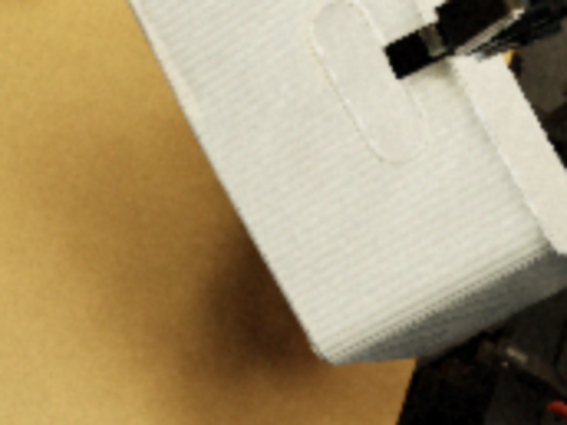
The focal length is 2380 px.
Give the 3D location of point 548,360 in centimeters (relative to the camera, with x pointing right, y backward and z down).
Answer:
(21.0, -188.4, 11.8)

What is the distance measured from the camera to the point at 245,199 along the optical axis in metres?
1.45

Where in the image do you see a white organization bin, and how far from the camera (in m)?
(281,77), 1.441 m

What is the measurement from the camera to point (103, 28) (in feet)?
5.96

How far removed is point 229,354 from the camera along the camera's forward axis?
1.77m

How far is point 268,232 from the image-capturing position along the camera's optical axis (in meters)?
1.44

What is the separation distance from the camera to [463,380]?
188.1cm

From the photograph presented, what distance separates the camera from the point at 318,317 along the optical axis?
4.696 ft

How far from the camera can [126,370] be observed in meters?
1.73

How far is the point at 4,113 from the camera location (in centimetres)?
175.8

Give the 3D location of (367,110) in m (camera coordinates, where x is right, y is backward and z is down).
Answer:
(0.064, -1.801, -0.077)
